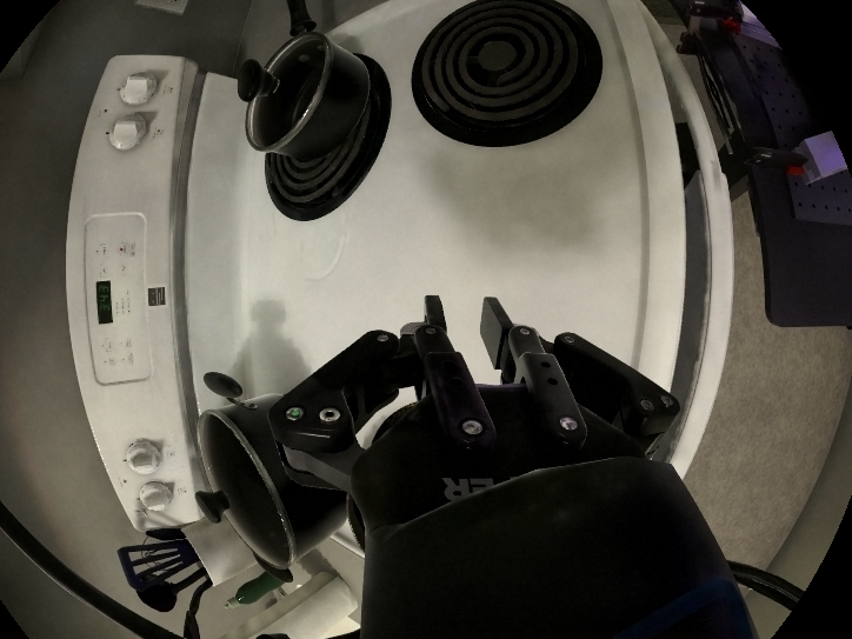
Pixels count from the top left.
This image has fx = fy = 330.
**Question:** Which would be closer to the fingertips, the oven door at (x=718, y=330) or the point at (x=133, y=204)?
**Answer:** the oven door

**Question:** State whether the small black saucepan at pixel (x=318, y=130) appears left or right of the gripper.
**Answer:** left

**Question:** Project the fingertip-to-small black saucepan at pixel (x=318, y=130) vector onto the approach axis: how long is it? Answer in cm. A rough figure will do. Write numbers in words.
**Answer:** eighteen centimetres

